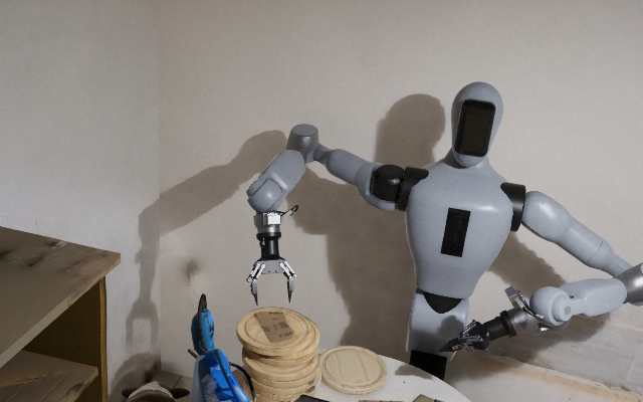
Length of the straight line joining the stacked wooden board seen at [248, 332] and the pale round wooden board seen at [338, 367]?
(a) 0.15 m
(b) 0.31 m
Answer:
(b) 0.31 m
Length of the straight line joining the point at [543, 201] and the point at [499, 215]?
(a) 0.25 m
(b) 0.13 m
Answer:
(b) 0.13 m
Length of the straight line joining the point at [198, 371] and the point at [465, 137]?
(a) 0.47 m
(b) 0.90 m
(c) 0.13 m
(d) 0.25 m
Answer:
(b) 0.90 m
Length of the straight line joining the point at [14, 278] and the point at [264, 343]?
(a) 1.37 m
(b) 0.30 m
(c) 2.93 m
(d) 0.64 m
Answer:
(d) 0.64 m
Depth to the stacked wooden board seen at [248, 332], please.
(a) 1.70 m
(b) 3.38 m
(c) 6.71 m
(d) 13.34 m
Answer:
(a) 1.70 m
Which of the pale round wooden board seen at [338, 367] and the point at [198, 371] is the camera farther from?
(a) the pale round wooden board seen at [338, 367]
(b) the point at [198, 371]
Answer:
(a) the pale round wooden board seen at [338, 367]
